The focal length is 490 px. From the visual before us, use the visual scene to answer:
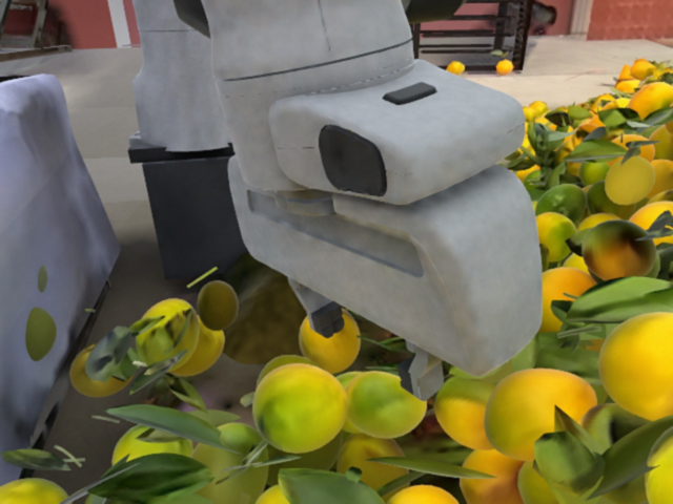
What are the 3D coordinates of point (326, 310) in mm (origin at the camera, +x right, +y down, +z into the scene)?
(-6, 37, 310)

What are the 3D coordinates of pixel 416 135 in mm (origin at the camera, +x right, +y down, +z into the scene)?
(25, -37, 154)

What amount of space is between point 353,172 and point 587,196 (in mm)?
491

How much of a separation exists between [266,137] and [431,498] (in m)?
0.188

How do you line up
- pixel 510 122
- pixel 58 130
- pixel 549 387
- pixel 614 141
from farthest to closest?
pixel 614 141 > pixel 58 130 > pixel 549 387 > pixel 510 122

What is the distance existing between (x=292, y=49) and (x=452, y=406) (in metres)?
0.211

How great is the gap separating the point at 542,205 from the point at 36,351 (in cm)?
53.5

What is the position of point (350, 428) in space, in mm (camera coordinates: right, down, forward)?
(9, 118, 324)

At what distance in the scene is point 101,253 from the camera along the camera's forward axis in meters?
0.575

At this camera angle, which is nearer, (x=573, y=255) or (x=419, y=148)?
(x=419, y=148)

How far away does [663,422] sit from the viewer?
0.185m

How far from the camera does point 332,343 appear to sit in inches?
15.25

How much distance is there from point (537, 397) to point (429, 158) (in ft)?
0.464

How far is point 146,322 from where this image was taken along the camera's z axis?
0.386 m

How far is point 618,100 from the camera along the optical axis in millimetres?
806

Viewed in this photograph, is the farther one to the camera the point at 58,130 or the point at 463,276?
the point at 58,130

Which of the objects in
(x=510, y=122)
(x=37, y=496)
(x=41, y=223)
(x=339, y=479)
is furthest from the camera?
(x=41, y=223)

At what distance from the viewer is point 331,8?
174 millimetres

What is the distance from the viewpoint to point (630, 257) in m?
0.296

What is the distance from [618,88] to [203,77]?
1500mm

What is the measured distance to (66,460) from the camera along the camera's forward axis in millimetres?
352

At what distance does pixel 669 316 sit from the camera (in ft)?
0.730

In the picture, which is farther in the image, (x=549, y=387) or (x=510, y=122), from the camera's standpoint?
(x=549, y=387)
